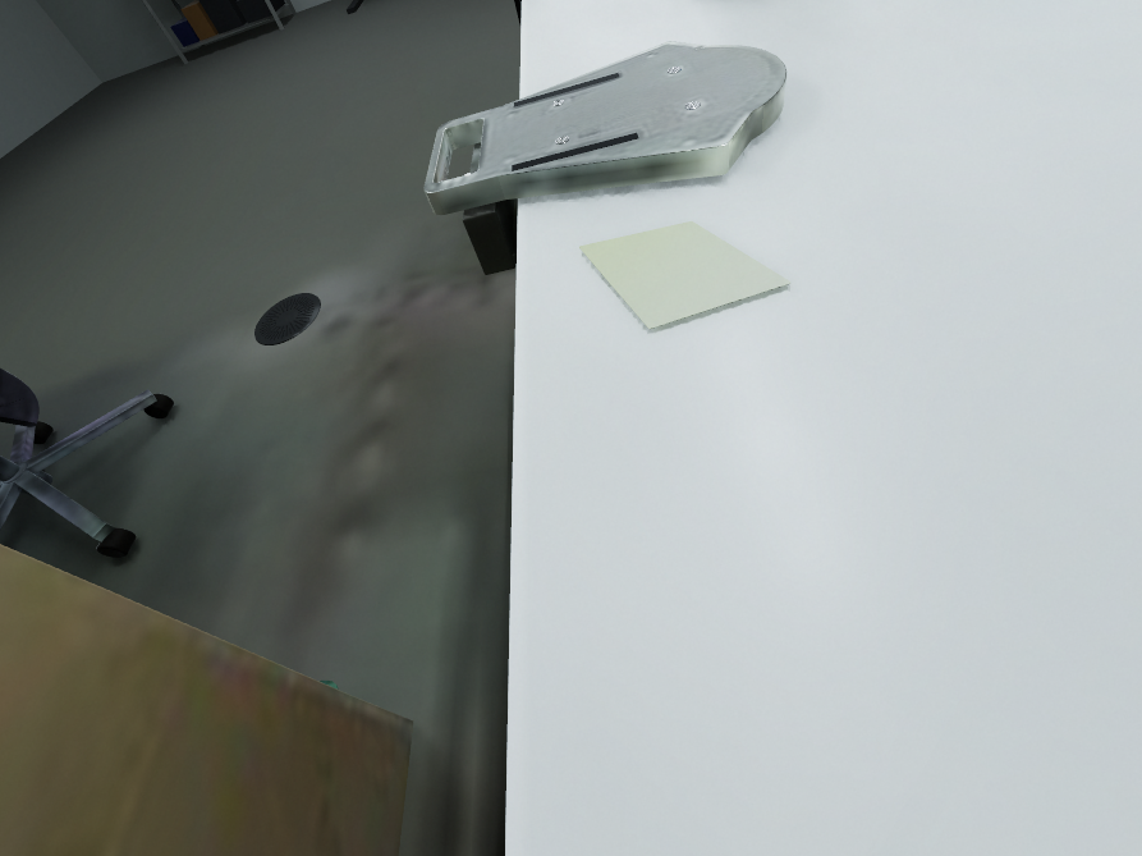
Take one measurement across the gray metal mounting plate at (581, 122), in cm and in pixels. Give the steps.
True size: about 28.2 cm
Opposite edges: (437, 214), (782, 60)
Size in pixels = sqrt((782 - 437)^2 + (214 - 60)^2) = 378 px
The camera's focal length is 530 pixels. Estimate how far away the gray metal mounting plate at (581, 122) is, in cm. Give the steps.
Depth = focal length * true size / size in pixels = 530 * 28.2 / 378 = 39.5 cm
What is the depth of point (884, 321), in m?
0.245
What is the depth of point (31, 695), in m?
0.333
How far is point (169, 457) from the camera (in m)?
1.325
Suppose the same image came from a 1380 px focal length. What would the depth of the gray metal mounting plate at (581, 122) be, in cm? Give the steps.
Depth = focal length * true size / size in pixels = 1380 * 28.2 / 378 = 103.0 cm
